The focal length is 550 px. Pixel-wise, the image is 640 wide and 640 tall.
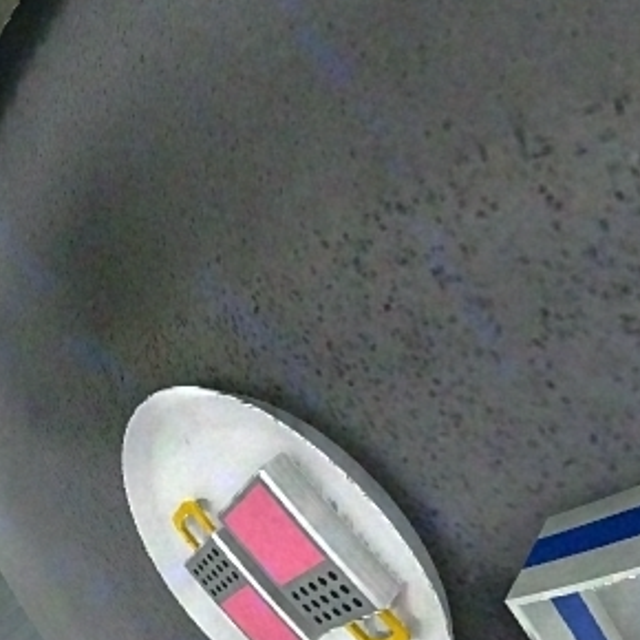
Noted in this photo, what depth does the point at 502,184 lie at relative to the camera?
0.429 feet

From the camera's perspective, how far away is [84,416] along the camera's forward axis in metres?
0.320

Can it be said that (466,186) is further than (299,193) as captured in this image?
No

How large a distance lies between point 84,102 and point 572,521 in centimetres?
26.1

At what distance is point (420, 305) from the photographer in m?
0.155

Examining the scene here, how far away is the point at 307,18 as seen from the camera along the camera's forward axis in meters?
0.151

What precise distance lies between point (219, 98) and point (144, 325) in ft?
0.365

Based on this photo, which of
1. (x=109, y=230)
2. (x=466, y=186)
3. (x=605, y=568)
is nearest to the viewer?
(x=605, y=568)

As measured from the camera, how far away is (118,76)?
212 mm

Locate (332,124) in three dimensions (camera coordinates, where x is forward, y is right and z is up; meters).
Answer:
(0.156, 0.002, 0.058)

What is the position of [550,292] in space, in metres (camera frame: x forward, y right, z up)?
(0.130, 0.058, 0.008)

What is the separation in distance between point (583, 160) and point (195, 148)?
135 millimetres

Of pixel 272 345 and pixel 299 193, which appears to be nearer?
pixel 299 193

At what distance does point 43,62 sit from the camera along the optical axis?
24.9cm

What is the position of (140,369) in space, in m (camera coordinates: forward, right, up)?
(0.259, -0.089, -0.022)

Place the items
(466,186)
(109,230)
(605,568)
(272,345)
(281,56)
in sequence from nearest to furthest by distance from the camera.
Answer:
(605,568)
(466,186)
(281,56)
(272,345)
(109,230)

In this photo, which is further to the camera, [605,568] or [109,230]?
[109,230]

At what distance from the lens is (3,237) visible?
1.082 ft

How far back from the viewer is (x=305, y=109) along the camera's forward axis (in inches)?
6.32

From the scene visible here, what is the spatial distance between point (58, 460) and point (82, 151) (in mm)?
247

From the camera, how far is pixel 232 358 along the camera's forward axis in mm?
213

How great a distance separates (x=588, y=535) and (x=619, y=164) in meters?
0.094

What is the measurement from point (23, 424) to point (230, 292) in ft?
1.039
